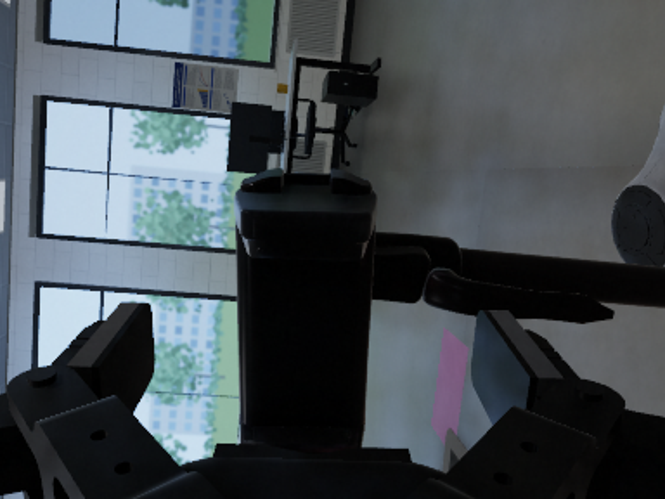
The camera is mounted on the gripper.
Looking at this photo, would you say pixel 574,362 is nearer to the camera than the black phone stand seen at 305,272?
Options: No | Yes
No
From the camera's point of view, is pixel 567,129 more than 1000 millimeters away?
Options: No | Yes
Yes
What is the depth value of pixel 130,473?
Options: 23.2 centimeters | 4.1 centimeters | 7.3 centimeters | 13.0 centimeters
7.3 centimeters
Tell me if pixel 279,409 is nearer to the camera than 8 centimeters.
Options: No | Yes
No
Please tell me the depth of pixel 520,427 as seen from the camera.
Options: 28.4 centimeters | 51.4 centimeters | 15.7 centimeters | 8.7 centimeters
8.7 centimeters
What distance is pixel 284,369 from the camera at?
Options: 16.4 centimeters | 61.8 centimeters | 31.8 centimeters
16.4 centimeters
